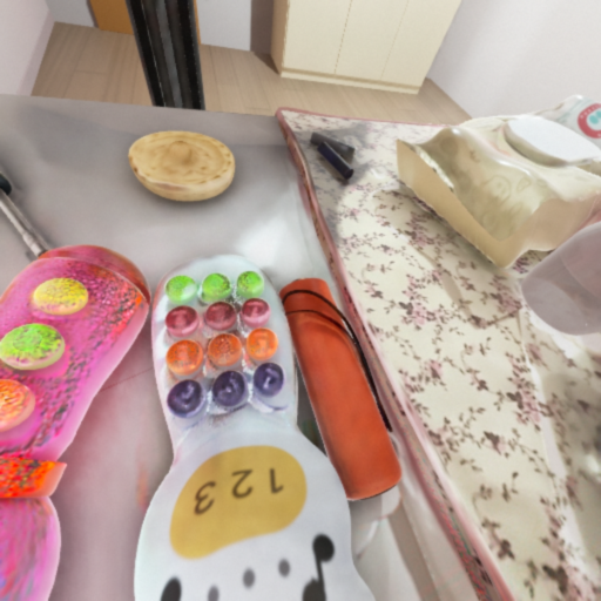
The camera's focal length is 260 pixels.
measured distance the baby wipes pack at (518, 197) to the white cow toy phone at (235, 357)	8.0 inches
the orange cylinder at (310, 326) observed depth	5.2 inches
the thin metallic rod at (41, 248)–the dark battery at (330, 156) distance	8.4 inches
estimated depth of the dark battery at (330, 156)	9.0 inches
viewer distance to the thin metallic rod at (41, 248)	5.6 inches
